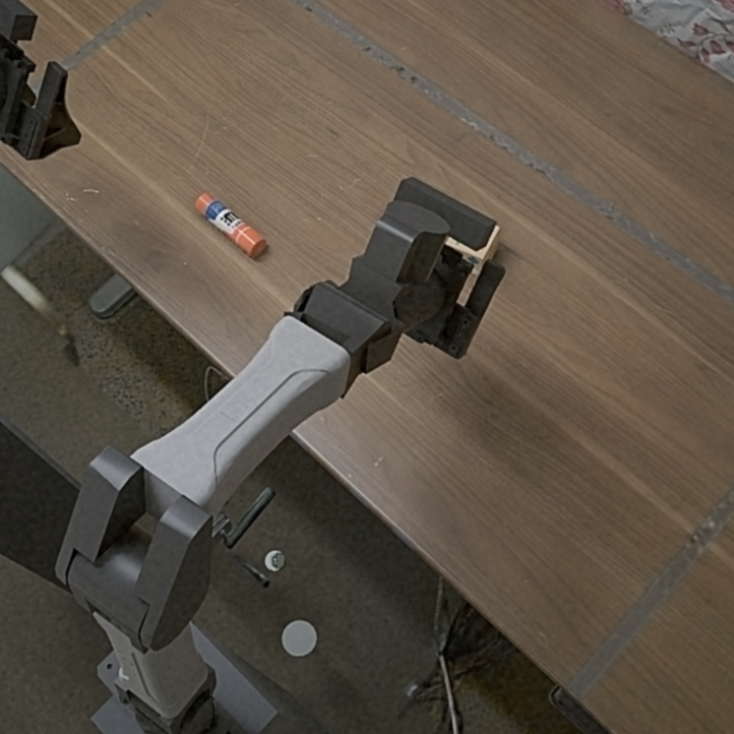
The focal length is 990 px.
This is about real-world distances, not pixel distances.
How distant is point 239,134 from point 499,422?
1.732ft

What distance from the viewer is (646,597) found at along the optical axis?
1047 mm

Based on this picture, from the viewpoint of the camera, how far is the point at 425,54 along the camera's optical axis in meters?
1.352

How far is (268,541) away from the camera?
1.980m

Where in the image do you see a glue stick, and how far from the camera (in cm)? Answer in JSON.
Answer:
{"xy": [224, 215], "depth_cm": 123.5}

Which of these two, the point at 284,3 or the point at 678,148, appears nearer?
the point at 678,148

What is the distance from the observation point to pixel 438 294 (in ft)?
2.987

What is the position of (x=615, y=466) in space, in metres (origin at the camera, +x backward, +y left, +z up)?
(-1.106, -0.278, -0.112)

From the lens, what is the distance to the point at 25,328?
7.236ft

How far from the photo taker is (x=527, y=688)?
1.841m

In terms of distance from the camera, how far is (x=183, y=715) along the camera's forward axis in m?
0.892

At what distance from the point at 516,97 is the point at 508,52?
7.7cm

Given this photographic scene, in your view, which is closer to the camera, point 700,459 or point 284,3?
point 700,459

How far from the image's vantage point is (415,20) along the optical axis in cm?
137.7

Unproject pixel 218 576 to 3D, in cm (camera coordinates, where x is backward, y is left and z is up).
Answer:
(-195.8, 29.4, -41.5)

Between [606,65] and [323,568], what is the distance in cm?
109.8

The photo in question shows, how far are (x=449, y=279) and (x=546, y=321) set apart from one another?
29.8cm

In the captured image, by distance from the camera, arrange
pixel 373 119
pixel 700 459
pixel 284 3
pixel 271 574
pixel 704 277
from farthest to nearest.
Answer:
pixel 271 574 > pixel 284 3 > pixel 373 119 > pixel 704 277 > pixel 700 459
